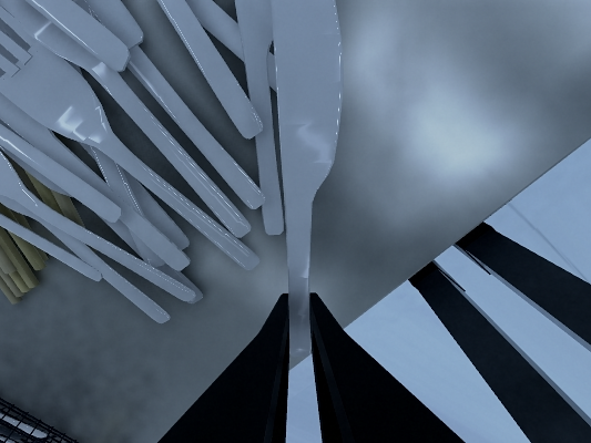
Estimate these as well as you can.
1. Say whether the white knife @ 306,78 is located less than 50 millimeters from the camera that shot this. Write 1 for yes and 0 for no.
0
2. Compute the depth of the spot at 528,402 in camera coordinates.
229 millimeters
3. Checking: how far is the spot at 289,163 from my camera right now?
76 millimeters
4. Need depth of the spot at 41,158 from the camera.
94 millimeters
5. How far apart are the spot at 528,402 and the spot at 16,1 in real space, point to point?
434 millimeters
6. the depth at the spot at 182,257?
128 millimeters
